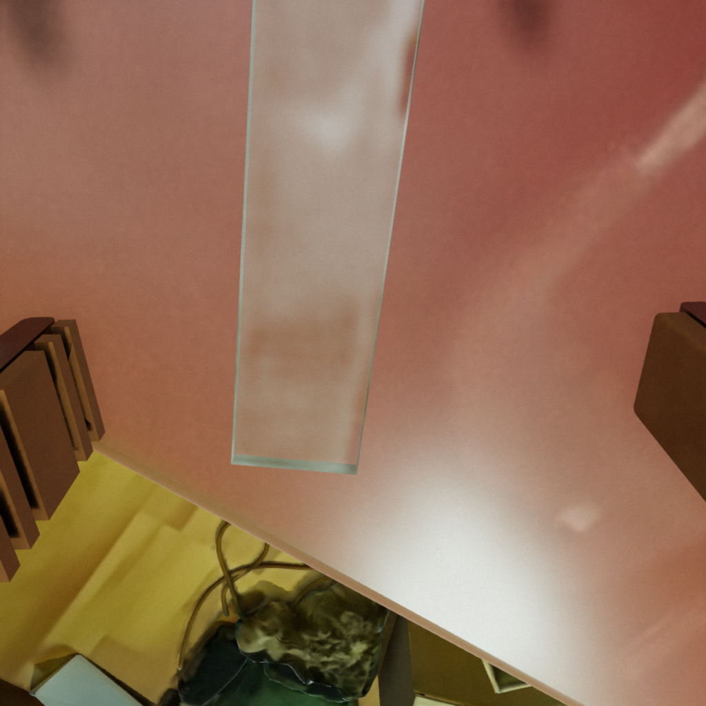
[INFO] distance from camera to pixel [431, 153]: 10.1cm.
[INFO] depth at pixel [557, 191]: 10.4cm.
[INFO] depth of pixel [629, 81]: 9.7cm.
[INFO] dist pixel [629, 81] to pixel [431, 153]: 3.5cm.
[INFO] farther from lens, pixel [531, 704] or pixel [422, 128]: Pixel [531, 704].
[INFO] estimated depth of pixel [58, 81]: 9.6cm.
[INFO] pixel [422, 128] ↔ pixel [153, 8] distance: 4.7cm.
